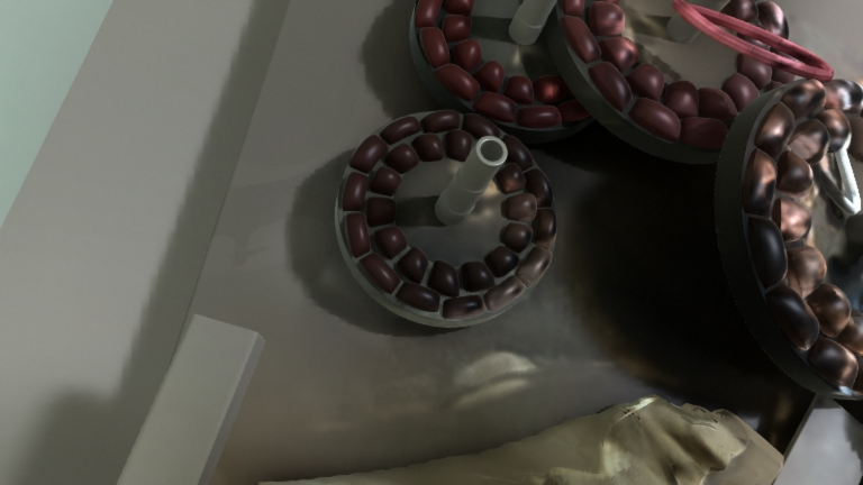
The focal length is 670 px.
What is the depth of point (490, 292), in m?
0.34
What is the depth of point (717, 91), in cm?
37.7
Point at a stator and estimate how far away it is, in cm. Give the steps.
Location: (469, 239)
Opposite edges: (382, 126), (507, 309)
Size in pixels = √((507 - 382)² + (309 - 126)²) = 222 px
True size ≈ 11.7 cm
Depth = focal length · true size / size in pixels = 670 · 11.7 / 222 = 35.3 cm
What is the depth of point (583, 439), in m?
0.32
